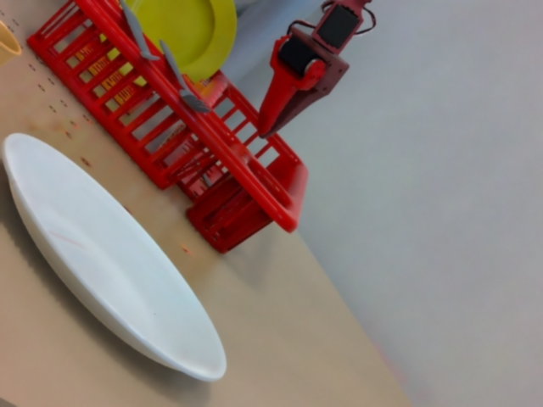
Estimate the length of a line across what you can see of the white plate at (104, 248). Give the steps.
Real span ≈ 19.1 cm
Edges: (2, 142), (214, 380)
Apparent span = √((214 - 2)² + (380 - 142)²) = 319 px
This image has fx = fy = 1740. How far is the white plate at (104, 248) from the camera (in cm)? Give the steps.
Distance from the camera = focal length × real span / apparent span = 1740 × 19.1 / 319 = 104.2 cm
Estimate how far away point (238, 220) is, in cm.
144.3
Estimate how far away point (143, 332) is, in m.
1.063
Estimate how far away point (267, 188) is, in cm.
144.3
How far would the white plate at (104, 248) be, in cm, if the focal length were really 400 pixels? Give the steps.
Distance from the camera = focal length × real span / apparent span = 400 × 19.1 / 319 = 23.9 cm
